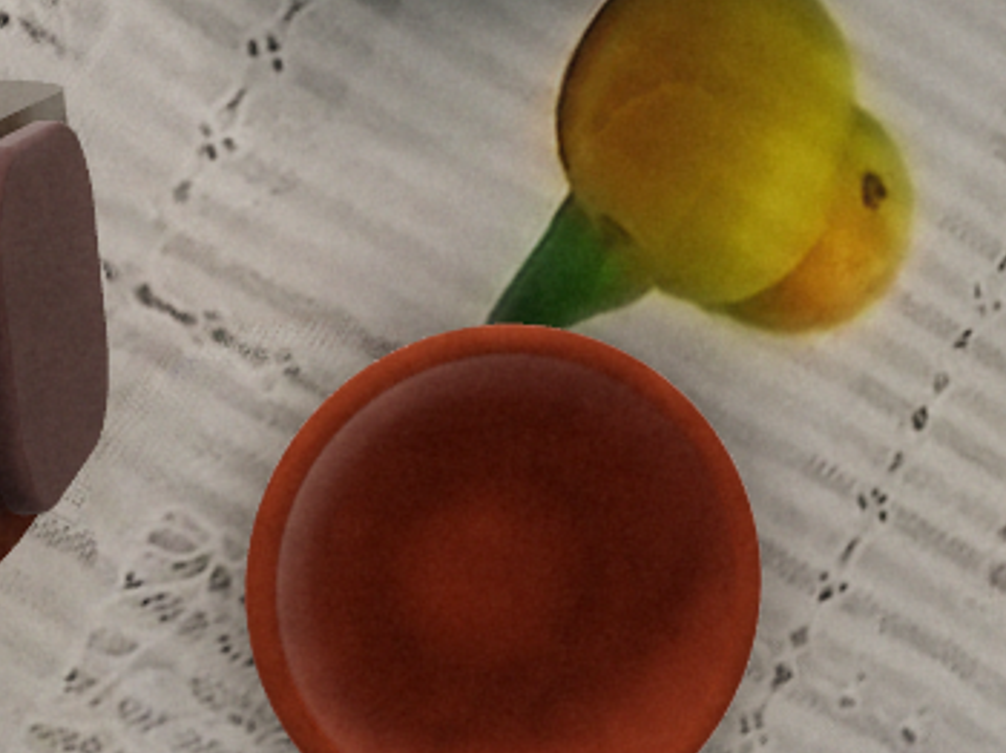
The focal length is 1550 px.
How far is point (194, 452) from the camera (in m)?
0.24
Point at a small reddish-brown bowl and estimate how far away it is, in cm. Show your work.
Pixel: (426, 567)
Endpoints: (245, 586), (761, 586)
Span in pixels = 761 - 245 = 516 px
Real span ≈ 7.4 cm
Depth = focal length × real span / span in pixels = 1550 × 7.4 / 516 = 22.2 cm
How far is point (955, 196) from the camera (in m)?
0.27
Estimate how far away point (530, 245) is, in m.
0.25
